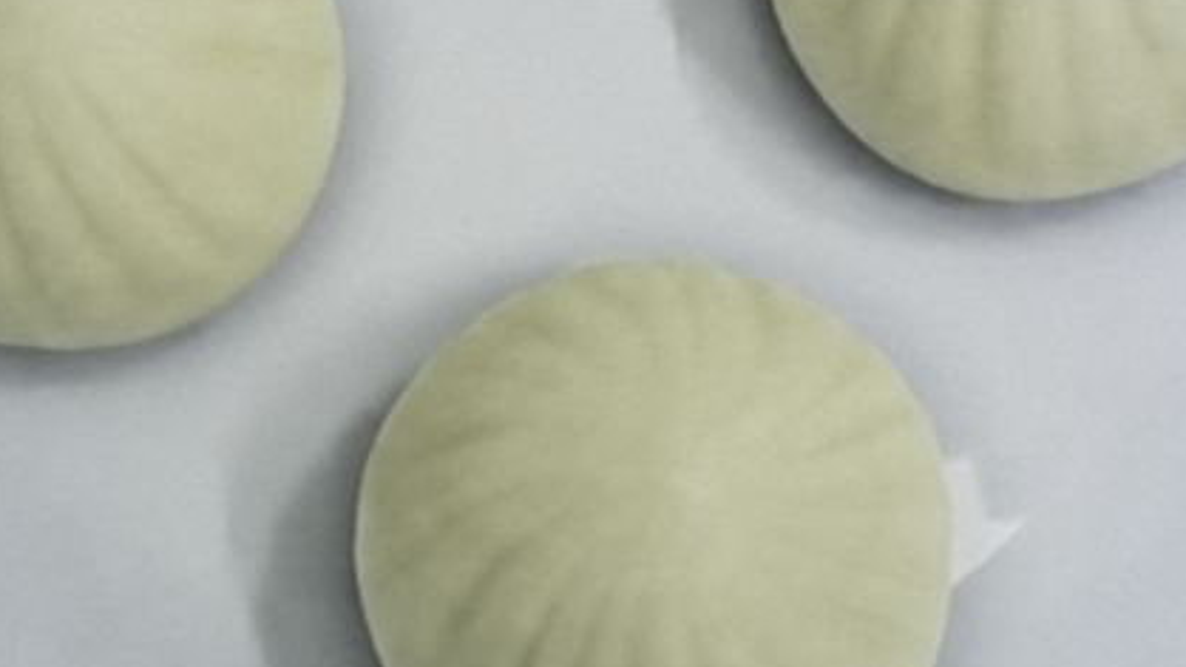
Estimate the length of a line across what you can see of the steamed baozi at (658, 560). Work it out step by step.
Physical size ≈ 7.5 cm
Edge pixels: (355, 560), (952, 560)
Size in the image = 952 - 355 = 597 px
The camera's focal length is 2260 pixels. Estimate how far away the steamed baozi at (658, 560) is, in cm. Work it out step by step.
Distance from the camera = focal length · physical size / size in the image = 2260 · 7.5 / 597 = 28.4 cm
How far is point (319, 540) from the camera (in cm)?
31.3
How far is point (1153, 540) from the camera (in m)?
0.313
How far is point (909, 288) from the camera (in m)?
0.326
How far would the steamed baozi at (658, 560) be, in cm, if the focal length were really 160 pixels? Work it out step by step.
Distance from the camera = focal length · physical size / size in the image = 160 · 7.5 / 597 = 2.0 cm
